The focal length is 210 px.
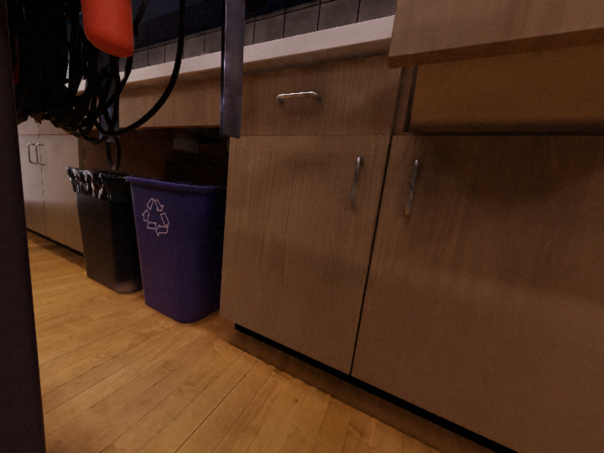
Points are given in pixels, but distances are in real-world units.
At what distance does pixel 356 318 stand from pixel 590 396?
38.1 centimetres

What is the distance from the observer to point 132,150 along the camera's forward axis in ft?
3.787

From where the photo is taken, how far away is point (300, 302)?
1.774 feet

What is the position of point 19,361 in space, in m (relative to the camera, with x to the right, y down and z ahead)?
(-0.173, 0.083, 0.132)

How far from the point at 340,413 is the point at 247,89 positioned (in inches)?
33.79

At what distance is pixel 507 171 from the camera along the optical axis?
34.2 centimetres

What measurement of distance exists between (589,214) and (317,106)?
510 mm

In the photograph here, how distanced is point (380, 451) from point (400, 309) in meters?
0.305

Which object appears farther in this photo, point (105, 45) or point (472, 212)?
point (472, 212)

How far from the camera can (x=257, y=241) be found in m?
0.582

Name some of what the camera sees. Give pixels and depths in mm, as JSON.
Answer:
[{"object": "wooden drawer", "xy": [325, 87], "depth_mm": 460}, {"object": "cabinet door", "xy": [291, 202], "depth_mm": 525}]

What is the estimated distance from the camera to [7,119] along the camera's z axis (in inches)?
4.44

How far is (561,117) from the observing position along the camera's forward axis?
31.1cm

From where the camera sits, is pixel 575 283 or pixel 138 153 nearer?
pixel 575 283

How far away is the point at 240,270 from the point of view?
2.035 ft

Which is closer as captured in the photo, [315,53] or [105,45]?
[105,45]

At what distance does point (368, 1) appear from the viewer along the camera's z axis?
0.930 metres

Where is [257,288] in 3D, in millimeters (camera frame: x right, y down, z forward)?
(-128, 181, 599)
